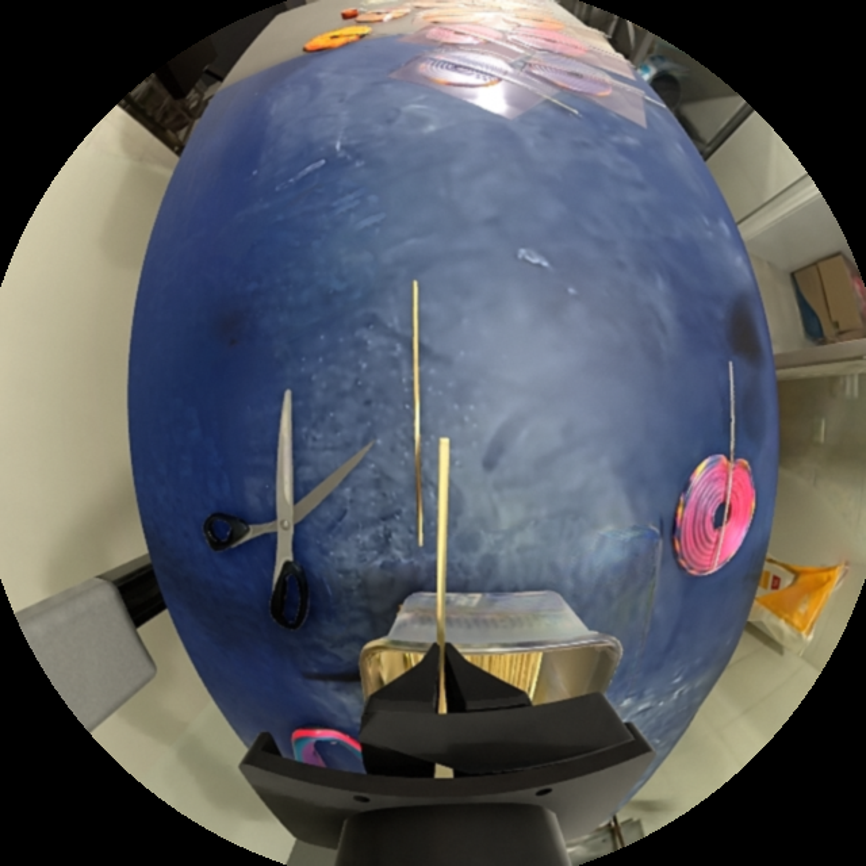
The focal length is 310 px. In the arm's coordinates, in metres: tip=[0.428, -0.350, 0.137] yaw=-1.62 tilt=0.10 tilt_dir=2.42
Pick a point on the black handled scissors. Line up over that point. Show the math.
Black handled scissors: at (284, 481)
Where the gripper would land: (447, 551)
Offset right in the image: about -0.149 m
Offset up in the image: about 0.061 m
Image right, in the arm's axes = (cos(yaw), sin(yaw)) = (cos(-1.62), sin(-1.62)) = (-0.049, -0.999)
Image up, in the arm's axes = (-sin(yaw), cos(yaw)) = (0.999, -0.049)
Move = offset right * image right + offset up * image up = -0.149 * (-0.049, -0.999) + 0.061 * (0.999, -0.049) = (0.068, 0.146) m
New position = tip + move = (0.428, -0.350) + (0.068, 0.146) = (0.496, -0.204) m
Length of the move = sqrt(0.068^2 + 0.146^2) = 0.161 m
Already lined up (within 0.02 m)? 0.161 >= 0.02, so no
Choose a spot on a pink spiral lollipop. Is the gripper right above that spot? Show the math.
Pink spiral lollipop: at (716, 481)
Where the gripper would land: (447, 551)
Offset right in the image: about 0.294 m
Offset up in the image: about 0.056 m
Image right, in the arm's axes = (cos(yaw), sin(yaw)) = (cos(-1.62), sin(-1.62)) = (-0.049, -0.999)
Image up, in the arm's axes = (-sin(yaw), cos(yaw)) = (0.999, -0.049)
Move = offset right * image right + offset up * image up = 0.294 * (-0.049, -0.999) + 0.056 * (0.999, -0.049) = (0.042, -0.296) m
New position = tip + move = (0.428, -0.350) + (0.042, -0.296) = (0.470, -0.646) m
Length of the move = sqrt(0.042^2 + (-0.296)^2) = 0.299 m
Lined up (within 0.02 m)? 0.299 >= 0.02, so no
